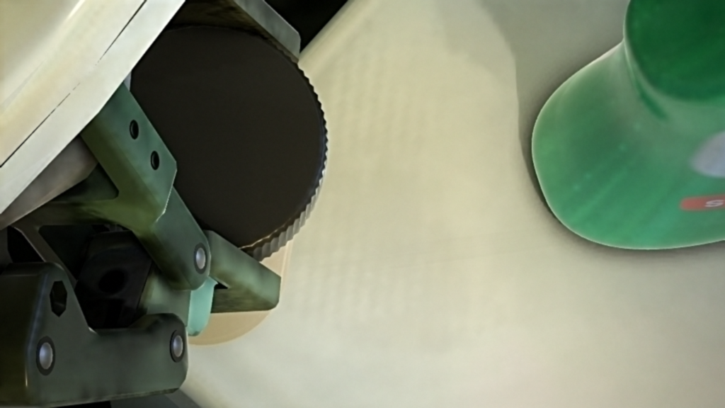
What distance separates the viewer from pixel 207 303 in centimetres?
43.4

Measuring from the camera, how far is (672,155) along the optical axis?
21.76 inches

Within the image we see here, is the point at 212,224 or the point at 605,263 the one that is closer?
the point at 212,224

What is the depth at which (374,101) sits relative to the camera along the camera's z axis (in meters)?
0.621

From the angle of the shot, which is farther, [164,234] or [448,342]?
[448,342]

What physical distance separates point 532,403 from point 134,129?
0.238 m

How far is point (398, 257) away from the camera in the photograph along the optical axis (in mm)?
611

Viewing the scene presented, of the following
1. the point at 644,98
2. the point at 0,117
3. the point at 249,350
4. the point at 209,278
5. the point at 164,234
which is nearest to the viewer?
the point at 0,117

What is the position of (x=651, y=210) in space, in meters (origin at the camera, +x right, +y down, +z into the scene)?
(0.074, 0.002, 0.586)

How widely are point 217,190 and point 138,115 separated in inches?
2.34

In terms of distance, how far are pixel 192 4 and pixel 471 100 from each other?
186 mm

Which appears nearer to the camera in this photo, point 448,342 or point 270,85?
point 270,85

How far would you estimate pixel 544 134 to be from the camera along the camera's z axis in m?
0.605

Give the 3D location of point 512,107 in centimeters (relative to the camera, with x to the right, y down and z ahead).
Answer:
(4.1, -2.6, 62.3)

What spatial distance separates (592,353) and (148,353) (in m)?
0.231

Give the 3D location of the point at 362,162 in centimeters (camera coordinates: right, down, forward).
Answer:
(0.0, -1.1, 61.6)

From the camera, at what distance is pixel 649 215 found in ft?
1.933

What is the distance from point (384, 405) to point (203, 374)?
1.88 inches

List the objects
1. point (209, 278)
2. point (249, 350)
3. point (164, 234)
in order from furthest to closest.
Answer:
point (249, 350) → point (209, 278) → point (164, 234)

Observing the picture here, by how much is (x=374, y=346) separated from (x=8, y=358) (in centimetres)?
25.0

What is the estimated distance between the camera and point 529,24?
2.064 feet

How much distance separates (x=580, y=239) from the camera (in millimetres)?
615

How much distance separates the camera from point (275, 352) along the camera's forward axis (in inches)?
23.70
